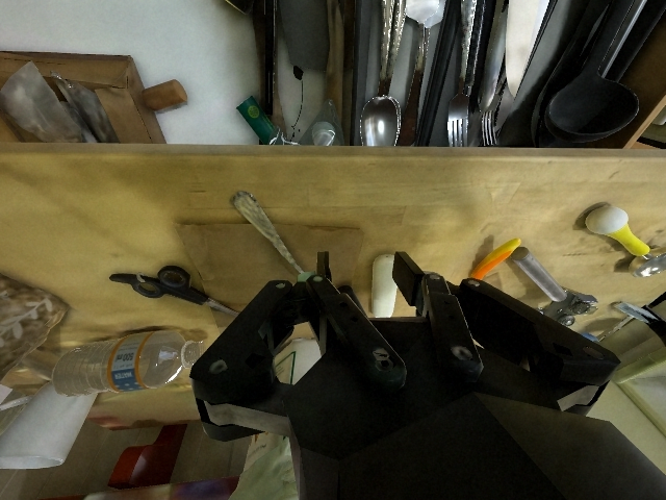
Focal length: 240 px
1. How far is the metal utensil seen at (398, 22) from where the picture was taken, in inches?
10.4 inches
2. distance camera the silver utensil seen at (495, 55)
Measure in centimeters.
29.3 centimeters
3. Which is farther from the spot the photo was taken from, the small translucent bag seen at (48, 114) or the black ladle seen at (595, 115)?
the black ladle
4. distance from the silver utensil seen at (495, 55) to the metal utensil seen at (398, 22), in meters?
0.134 meters
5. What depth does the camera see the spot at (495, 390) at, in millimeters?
68 millimeters
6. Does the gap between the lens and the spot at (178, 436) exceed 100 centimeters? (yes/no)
no
